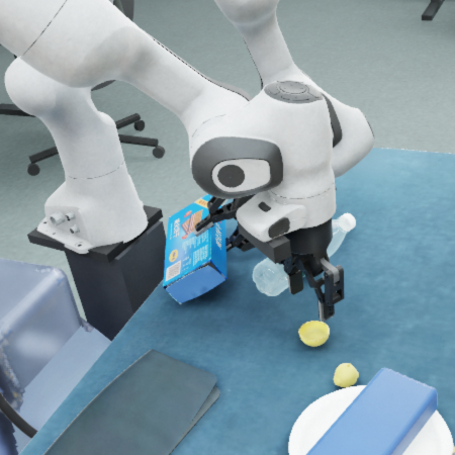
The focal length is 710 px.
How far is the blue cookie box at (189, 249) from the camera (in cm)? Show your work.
Real size ≈ 10.9 cm
Edge pixels: (165, 249), (226, 249)
Size in the image = 226 - 165 = 61 px
Depth = focal length · real size / size in the image = 710 · 10.9 / 61 = 126.9 cm
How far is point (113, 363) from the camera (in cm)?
108.7
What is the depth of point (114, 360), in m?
1.093
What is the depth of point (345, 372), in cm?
98.6
